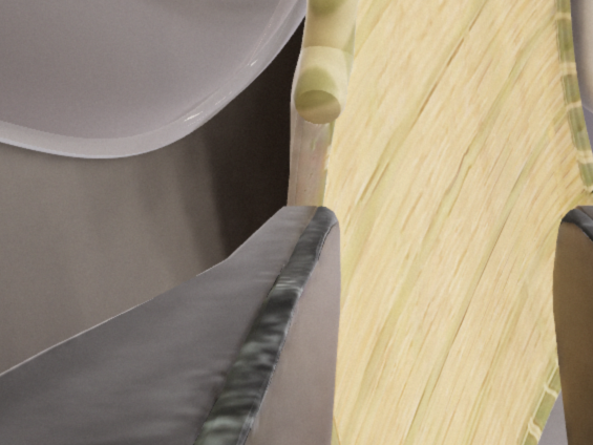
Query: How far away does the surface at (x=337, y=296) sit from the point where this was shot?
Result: 124 millimeters
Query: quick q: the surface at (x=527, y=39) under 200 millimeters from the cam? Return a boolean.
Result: False
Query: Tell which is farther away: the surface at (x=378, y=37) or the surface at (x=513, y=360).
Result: The surface at (x=513, y=360)
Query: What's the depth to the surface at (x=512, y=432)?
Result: 363 millimeters
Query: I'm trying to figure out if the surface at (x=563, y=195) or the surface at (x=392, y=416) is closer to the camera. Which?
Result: The surface at (x=392, y=416)
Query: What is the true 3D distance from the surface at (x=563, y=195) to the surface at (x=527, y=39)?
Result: 66 millimeters
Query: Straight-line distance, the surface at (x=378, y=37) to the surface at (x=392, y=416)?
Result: 87 millimeters
